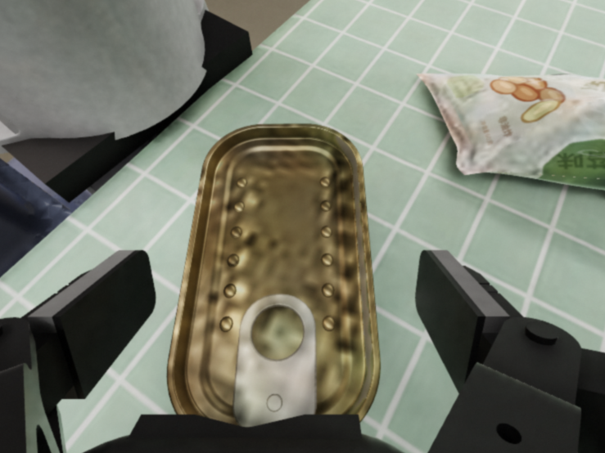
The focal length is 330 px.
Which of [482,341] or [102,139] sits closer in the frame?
[482,341]

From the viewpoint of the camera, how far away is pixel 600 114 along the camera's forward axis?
162mm

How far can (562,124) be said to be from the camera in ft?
0.56

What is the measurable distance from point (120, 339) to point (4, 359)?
0.04 m

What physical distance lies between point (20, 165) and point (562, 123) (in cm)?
86.2

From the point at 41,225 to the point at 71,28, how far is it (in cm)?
26.9

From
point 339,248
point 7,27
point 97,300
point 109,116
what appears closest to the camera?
point 97,300

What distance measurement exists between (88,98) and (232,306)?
16.7 centimetres

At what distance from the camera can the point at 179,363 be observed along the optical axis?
86mm

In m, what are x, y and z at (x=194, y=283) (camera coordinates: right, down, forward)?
(-0.031, 0.016, 0.096)

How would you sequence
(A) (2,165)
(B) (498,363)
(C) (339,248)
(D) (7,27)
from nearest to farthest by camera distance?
(B) (498,363) → (C) (339,248) → (D) (7,27) → (A) (2,165)

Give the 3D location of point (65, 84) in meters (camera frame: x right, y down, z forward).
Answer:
(-0.127, -0.076, 0.182)

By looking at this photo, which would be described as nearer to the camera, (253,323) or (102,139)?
(253,323)

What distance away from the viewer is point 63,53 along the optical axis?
0.17 meters

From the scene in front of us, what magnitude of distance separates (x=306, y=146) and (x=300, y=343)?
0.221 ft

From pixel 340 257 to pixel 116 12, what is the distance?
0.17 m

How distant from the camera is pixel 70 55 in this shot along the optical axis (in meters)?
0.17

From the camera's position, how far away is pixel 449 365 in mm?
80

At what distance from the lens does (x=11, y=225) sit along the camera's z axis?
0.33 metres

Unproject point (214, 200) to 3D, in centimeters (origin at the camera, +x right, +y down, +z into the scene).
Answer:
(-2.9, -0.8, 11.0)

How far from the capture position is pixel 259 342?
90 millimetres

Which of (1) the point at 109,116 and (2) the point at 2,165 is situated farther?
(2) the point at 2,165

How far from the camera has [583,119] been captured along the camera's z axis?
0.17 m
